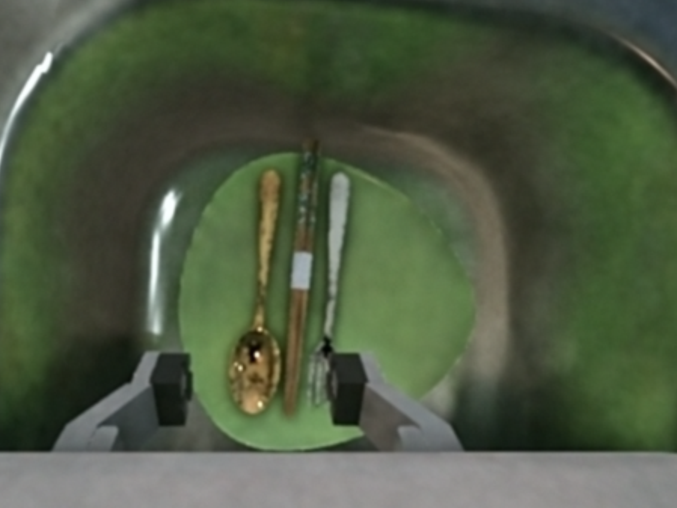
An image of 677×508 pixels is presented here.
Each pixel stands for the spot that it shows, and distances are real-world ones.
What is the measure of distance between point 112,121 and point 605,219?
12.47 inches

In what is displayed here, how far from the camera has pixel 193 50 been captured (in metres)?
0.212

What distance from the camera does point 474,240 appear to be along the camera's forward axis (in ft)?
1.345

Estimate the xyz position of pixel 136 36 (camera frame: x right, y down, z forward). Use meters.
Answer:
(-0.103, -0.108, 0.181)

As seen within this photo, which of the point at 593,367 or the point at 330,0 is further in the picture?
the point at 593,367

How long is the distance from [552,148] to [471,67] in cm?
8.7

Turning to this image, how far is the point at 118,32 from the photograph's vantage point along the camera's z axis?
172mm

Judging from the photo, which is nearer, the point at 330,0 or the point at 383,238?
the point at 330,0

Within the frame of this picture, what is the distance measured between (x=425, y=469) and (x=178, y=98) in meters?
0.259

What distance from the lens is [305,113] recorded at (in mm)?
304

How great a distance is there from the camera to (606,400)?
27.4 centimetres

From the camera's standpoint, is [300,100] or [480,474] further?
[300,100]

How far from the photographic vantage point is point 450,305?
0.341 meters

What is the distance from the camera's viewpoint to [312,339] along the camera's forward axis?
31.9 cm

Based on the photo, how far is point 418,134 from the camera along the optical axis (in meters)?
0.344

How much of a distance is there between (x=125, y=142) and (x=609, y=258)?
326mm

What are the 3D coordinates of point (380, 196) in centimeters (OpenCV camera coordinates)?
(2.8, -4.6, 33.2)
